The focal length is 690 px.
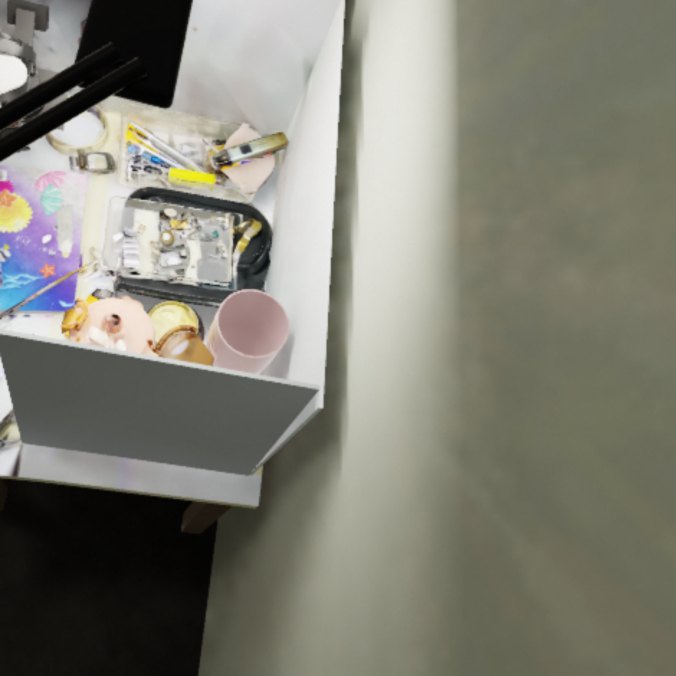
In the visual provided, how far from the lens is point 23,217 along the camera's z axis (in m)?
0.88

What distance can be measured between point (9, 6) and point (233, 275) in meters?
0.41

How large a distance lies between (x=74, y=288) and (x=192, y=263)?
0.16 meters

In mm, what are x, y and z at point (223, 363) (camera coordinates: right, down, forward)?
(-124, 27, 733)

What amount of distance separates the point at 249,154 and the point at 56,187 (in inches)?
10.38

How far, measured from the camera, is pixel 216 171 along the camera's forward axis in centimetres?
96.0

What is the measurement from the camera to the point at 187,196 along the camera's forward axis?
962 mm

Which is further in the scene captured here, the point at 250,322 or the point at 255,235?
the point at 255,235

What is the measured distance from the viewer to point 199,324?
807mm

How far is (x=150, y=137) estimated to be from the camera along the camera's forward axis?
0.97 m

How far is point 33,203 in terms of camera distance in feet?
2.91

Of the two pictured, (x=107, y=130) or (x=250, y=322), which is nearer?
(x=250, y=322)

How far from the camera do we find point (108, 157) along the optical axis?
3.115ft

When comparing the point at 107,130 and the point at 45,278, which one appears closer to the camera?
the point at 45,278

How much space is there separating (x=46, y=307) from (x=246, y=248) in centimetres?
28.1

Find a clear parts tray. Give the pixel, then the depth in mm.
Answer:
(196, 268), 922 mm

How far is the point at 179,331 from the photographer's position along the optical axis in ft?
2.27

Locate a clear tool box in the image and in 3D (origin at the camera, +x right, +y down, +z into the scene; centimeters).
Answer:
(197, 127), at (-20.8, -31.0, 100.7)

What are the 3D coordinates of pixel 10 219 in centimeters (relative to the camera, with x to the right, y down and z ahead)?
(-42.4, -15.4, 87.0)
